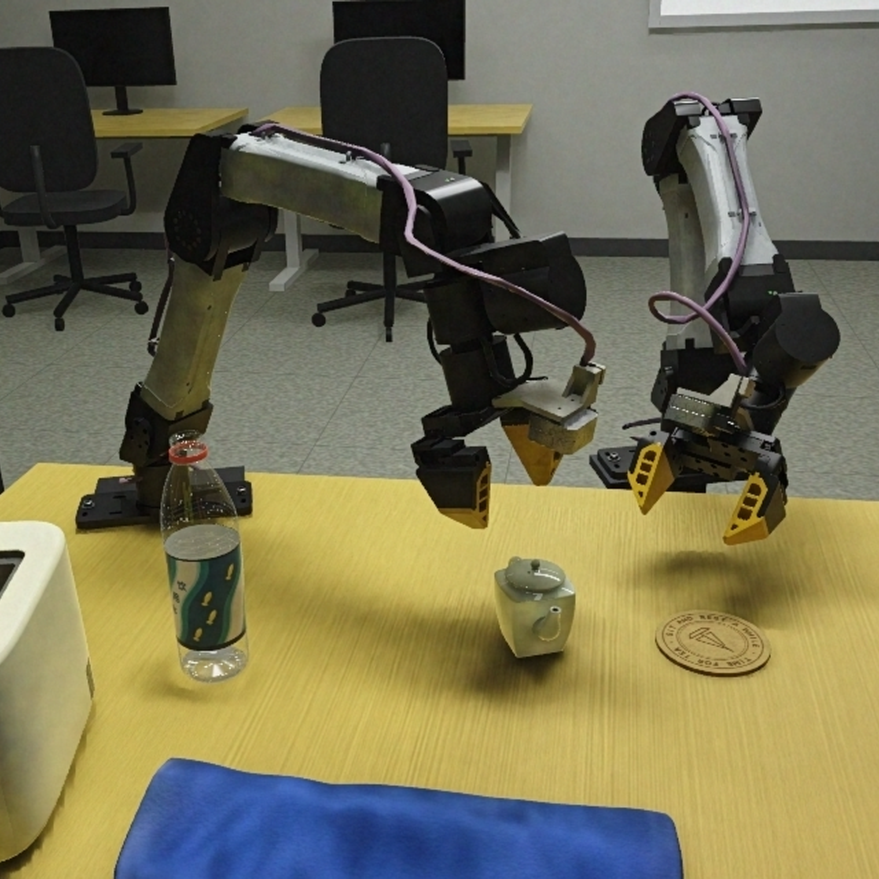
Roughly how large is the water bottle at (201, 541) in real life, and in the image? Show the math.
True size ≈ 22.1 cm
Edges: (186, 430), (220, 682)
Size in the image = √((220 - 186)² + (682 - 430)²) = 254 px
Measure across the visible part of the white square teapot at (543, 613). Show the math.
True size ≈ 6.7 cm
Edges: (497, 613), (574, 613)
Size in the image = 574 - 497 = 77 px
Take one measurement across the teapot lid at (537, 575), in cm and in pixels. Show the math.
True size ≈ 5.3 cm
Edges: (504, 575), (565, 575)
Size in the image = 565 - 504 = 61 px
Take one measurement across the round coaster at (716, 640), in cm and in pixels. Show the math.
True size ≈ 9.7 cm
Edges: (656, 643), (770, 643)
Size in the image = 770 - 656 = 114 px
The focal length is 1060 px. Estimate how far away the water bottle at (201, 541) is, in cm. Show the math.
Depth = focal length × true size / size in the image = 1060 × 22.1 / 254 = 92.2 cm
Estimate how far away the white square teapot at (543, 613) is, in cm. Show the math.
Depth = focal length × true size / size in the image = 1060 × 6.7 / 77 = 92.2 cm
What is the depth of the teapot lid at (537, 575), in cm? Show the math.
Depth = focal length × true size / size in the image = 1060 × 5.3 / 61 = 92.1 cm
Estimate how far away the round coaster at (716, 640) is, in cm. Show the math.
Depth = focal length × true size / size in the image = 1060 × 9.7 / 114 = 90.2 cm
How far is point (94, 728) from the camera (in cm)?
87.3
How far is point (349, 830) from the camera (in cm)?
71.5
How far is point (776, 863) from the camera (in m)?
0.707
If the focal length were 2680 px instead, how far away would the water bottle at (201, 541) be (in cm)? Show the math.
Depth = focal length × true size / size in the image = 2680 × 22.1 / 254 = 233.2 cm
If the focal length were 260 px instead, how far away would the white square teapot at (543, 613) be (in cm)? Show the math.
Depth = focal length × true size / size in the image = 260 × 6.7 / 77 = 22.6 cm
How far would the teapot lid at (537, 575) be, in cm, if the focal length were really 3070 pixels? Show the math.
Depth = focal length × true size / size in the image = 3070 × 5.3 / 61 = 266.7 cm
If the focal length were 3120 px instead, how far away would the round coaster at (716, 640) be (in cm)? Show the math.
Depth = focal length × true size / size in the image = 3120 × 9.7 / 114 = 265.5 cm
